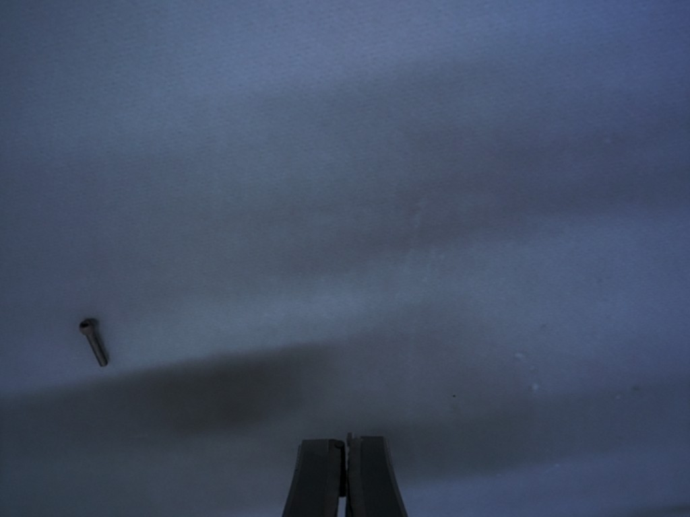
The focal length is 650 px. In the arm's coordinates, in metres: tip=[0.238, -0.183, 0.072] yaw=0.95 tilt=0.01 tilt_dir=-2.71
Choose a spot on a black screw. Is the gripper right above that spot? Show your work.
Black screw: pixel (87, 325)
Going straight down, the gripper lands at: (344, 340)
Gap right in the image ≈ -0.056 m
Gap up in the image ≈ 0.005 m
Image right, in the arm's axes = (cos(yaw), sin(yaw)) = (cos(0.95), sin(0.95)) = (0.582, 0.813)
Image up, in the arm's axes = (-sin(yaw), cos(yaw)) = (-0.813, 0.582)
Move = gap right · image right + gap up · image up = -0.056 · (0.582, 0.813) + 0.005 · (-0.813, 0.582) = (-0.037, -0.043) m
Target = tip + move = (0.238, -0.183) + (-0.037, -0.043) = (0.201, -0.226) m
Distance to move = √((-0.037)² + (-0.043)²) = 0.057 m
Lined up (within 0.02 m)? 0.057 ≥ 0.02, so no
